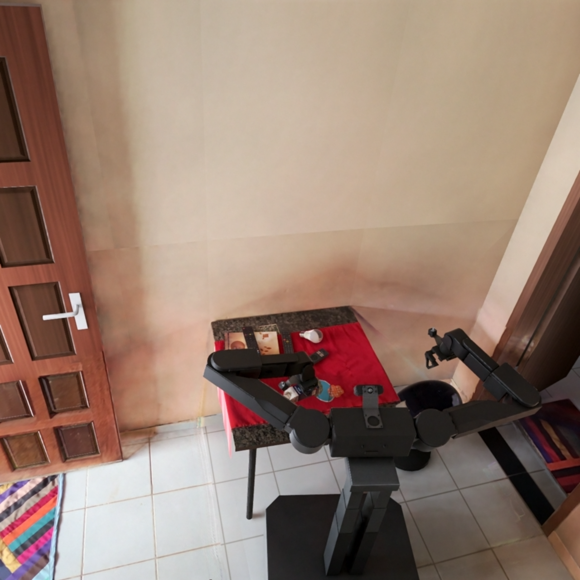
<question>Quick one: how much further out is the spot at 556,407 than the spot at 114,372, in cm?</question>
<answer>72 centimeters.</answer>
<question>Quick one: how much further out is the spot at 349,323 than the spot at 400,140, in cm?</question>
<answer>41 centimeters.</answer>
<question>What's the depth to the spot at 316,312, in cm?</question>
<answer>I'd estimate 243 centimeters.</answer>
